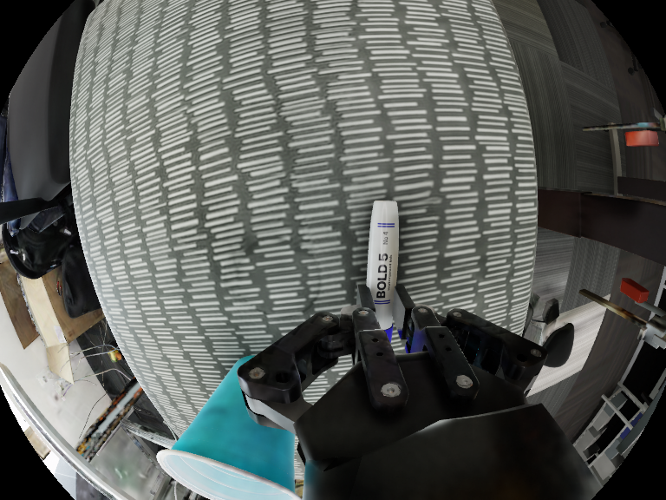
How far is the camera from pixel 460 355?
7.9 centimetres

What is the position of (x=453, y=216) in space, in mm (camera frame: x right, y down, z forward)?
(86, -24, 163)

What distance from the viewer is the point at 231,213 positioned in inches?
6.52

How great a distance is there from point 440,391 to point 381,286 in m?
0.09

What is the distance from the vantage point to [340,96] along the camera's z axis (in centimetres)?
14.3

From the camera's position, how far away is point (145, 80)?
0.442 feet

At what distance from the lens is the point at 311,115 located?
14.7 cm

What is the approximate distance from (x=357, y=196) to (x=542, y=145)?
39.47 inches

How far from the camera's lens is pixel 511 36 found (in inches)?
21.01

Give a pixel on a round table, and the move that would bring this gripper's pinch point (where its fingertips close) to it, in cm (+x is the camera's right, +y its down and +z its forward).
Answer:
(121, 401), offset (-63.3, 39.7, 25.6)

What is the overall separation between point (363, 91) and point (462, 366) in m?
0.17

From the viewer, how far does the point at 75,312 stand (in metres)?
0.63

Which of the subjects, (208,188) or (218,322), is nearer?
(208,188)

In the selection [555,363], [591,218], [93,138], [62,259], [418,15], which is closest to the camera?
[418,15]

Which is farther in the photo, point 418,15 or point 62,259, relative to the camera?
point 62,259

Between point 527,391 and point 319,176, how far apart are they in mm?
171

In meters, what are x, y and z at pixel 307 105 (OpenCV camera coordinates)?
(-0.017, -0.096, 0.145)

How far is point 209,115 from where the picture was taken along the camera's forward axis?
0.483 feet
